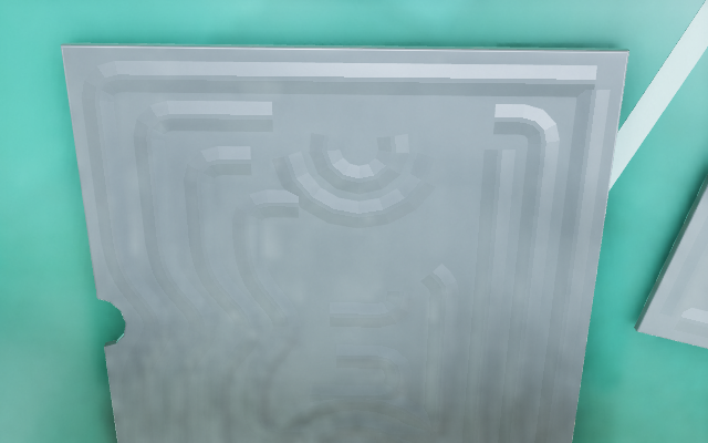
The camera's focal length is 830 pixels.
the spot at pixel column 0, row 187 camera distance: 11.3cm
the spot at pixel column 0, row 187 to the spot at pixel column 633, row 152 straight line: 8.5cm
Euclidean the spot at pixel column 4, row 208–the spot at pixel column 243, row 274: 3.4cm
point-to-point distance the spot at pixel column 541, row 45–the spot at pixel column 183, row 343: 6.4cm
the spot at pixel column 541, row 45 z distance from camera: 10.4cm
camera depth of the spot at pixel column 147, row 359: 12.1cm
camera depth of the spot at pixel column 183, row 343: 12.0cm
